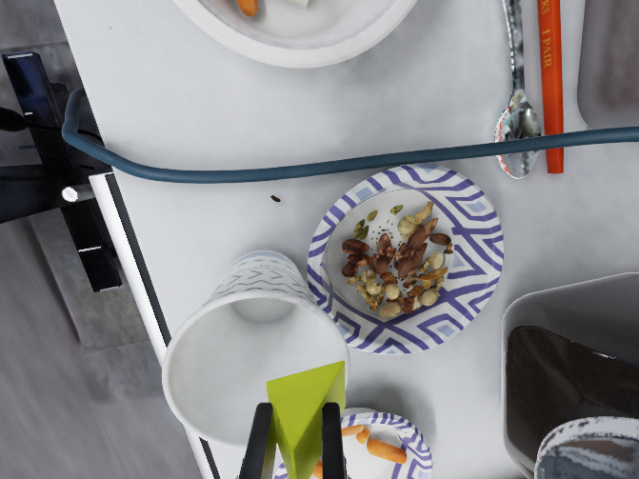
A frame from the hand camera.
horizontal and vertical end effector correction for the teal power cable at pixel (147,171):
10.2 cm left, then 7.7 cm up
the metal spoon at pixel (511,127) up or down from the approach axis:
up
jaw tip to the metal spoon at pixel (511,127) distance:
26.4 cm
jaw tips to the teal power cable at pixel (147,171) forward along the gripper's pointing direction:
11.9 cm
